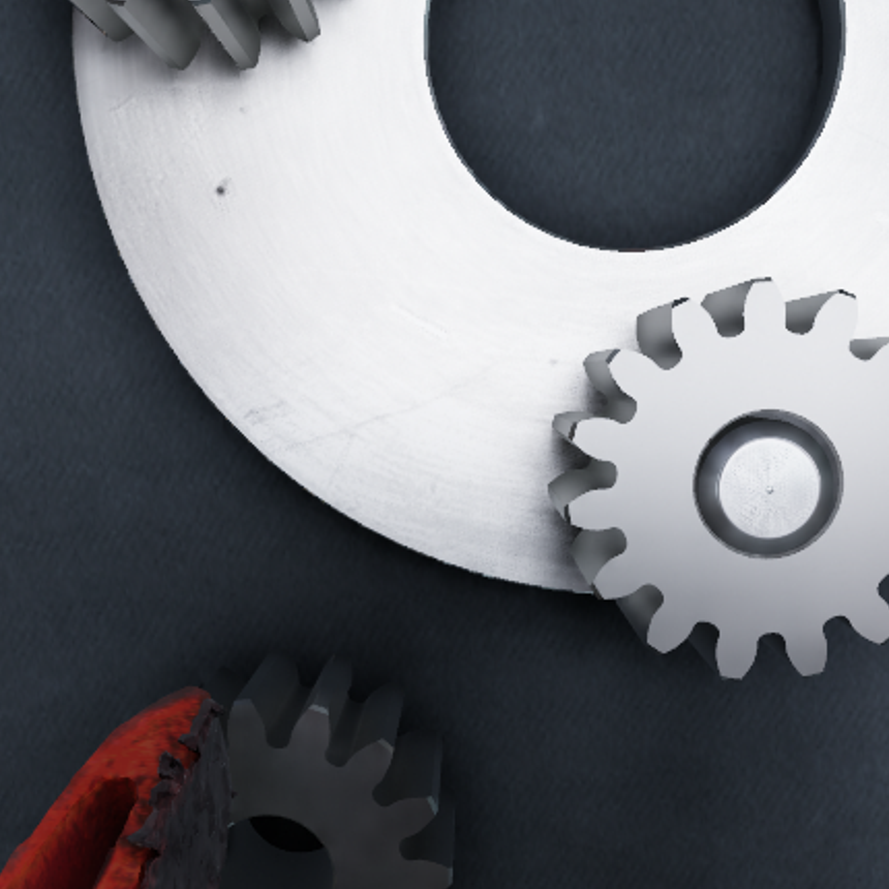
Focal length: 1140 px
The sideways correction needed to align the end effector with the gear at pixel (627,501) is 0.007 m to the right.
The distance from the fingertips to the surface at (763,662) is 0.062 m.
For the fingertips to be even with the gear at pixel (627,501), the arm must advance 0.027 m.
The TCP, moving up or down in the tool frame to center on the gear at pixel (627,501), needs to go 0.009 m up.
